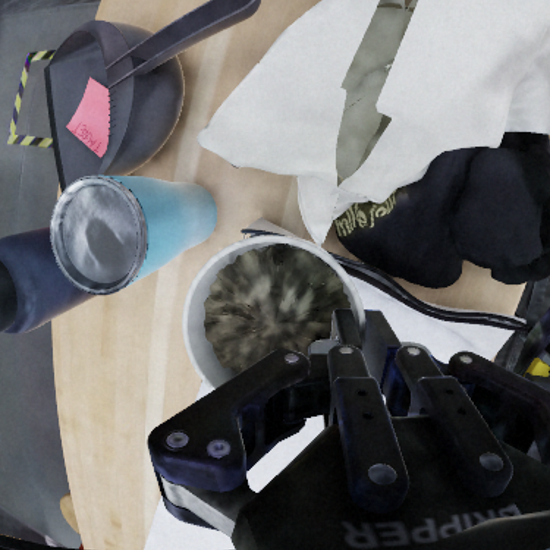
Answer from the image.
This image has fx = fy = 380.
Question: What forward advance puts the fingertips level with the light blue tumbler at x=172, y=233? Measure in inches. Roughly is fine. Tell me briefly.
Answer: Roughly 5 inches ahead of the tips.

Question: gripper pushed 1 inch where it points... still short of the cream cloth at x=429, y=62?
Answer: yes

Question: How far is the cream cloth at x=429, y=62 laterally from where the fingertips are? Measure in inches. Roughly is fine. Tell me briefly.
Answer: Approximately 2 inches right.

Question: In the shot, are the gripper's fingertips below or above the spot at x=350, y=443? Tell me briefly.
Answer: In the shot, the gripper's fingertips are above the spot at x=350, y=443.

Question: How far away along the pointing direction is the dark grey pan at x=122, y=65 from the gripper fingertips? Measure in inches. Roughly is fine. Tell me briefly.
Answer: 8 inches.

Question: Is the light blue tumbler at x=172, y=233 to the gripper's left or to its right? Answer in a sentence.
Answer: I'm going with left.

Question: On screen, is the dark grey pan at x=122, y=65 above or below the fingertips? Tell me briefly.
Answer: In the frame, the dark grey pan at x=122, y=65 is above the fingertips.

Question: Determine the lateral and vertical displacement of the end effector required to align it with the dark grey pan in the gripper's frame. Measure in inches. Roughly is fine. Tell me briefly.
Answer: 7 inches left and 7 inches up, roughly.

